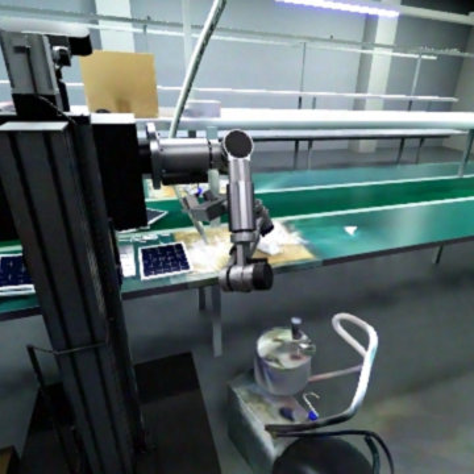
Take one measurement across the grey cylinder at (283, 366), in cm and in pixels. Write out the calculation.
Physical span ~ 23.2 cm
Edge pixels: (283, 326), (283, 394)
Span in the image = 394 - 326 = 68 px
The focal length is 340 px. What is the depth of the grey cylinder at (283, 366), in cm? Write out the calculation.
Distance from the camera = focal length * physical span / span in the image = 340 * 23.2 / 68 = 116.0 cm
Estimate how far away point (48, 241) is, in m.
0.531
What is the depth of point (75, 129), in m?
0.543
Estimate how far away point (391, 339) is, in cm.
191.4
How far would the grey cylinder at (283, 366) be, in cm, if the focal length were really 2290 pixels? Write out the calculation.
Distance from the camera = focal length * physical span / span in the image = 2290 * 23.2 / 68 = 781.3 cm
